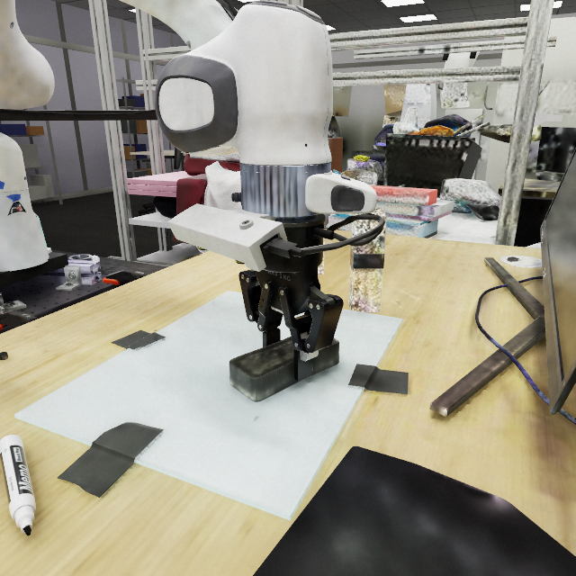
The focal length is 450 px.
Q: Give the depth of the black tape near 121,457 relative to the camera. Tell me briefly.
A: Around 38.8 centimeters.
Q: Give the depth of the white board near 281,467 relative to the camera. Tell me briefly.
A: Around 37.5 centimeters.
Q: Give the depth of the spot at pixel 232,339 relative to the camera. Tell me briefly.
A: Around 60.2 centimeters.
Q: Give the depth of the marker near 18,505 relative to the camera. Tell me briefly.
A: Around 32.3 centimeters.
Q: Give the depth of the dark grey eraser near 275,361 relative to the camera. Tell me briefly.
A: Around 48.6 centimeters.
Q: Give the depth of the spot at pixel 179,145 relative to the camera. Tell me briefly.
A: Around 44.5 centimeters.
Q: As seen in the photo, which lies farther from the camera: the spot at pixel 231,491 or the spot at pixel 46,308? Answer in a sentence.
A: The spot at pixel 46,308 is the more distant one.
